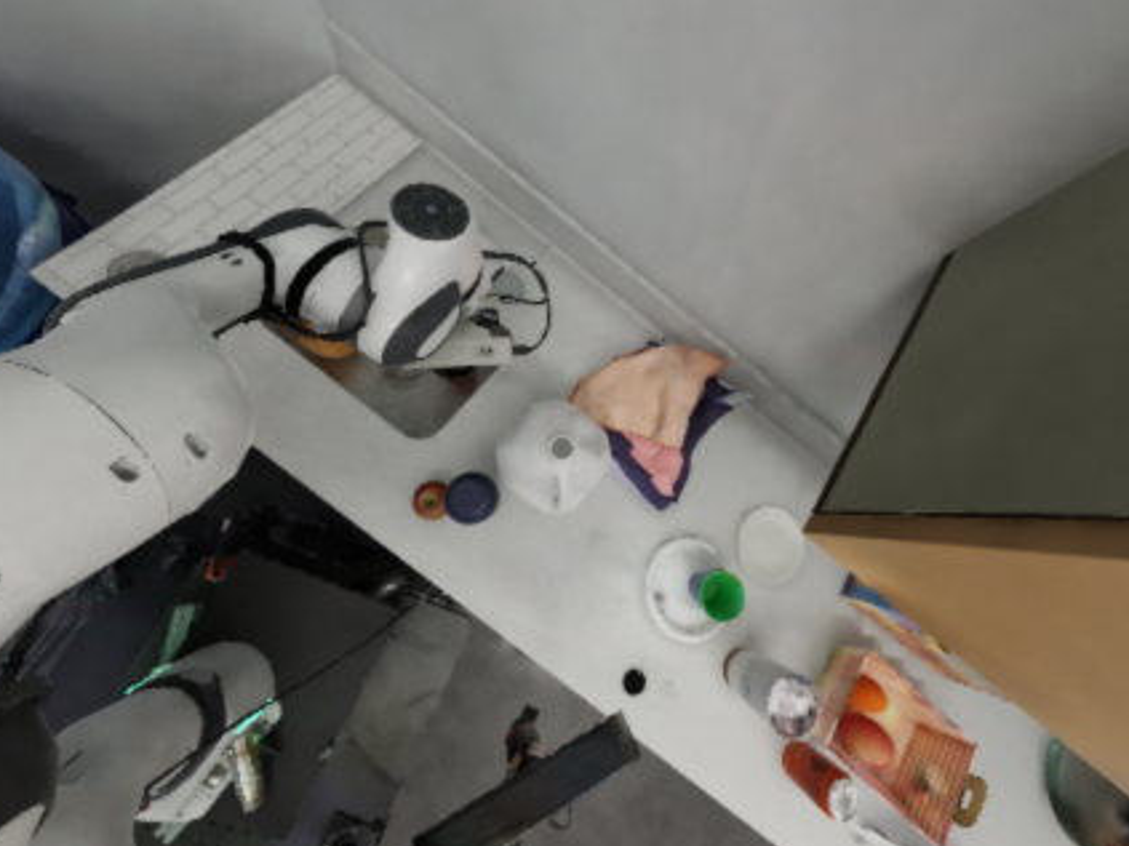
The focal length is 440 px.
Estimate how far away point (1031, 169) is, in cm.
37.4
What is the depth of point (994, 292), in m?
0.35
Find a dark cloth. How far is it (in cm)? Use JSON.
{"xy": [713, 398], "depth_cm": 82.5}
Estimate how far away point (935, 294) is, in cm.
42.5
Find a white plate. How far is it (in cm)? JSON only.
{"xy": [700, 556], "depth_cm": 83.3}
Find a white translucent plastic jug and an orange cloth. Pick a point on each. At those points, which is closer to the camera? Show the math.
White translucent plastic jug: at (561, 468), depth ≈ 58.6 cm
Orange cloth: at (663, 380), depth ≈ 82.2 cm
Compare the depths: 58.6 < 82.2
Closer to the camera: white translucent plastic jug
